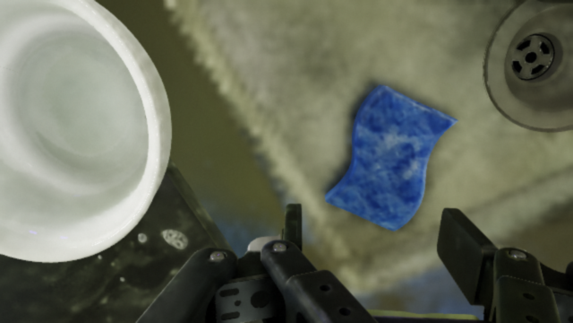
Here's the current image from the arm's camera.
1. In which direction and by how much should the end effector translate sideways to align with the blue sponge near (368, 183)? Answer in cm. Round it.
Right by 3 centimeters
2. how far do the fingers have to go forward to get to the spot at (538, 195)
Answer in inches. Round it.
About 6 inches
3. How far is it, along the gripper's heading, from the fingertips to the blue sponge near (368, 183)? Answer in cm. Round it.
About 15 centimeters
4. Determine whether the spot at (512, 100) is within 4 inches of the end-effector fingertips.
Nope
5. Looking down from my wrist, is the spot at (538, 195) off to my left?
Nope
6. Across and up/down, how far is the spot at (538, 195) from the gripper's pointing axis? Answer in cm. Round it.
Right by 18 centimeters / down by 4 centimeters
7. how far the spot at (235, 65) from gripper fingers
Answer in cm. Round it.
About 20 centimeters
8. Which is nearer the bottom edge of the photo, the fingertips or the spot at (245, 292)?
The spot at (245, 292)
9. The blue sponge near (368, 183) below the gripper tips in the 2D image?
Nope
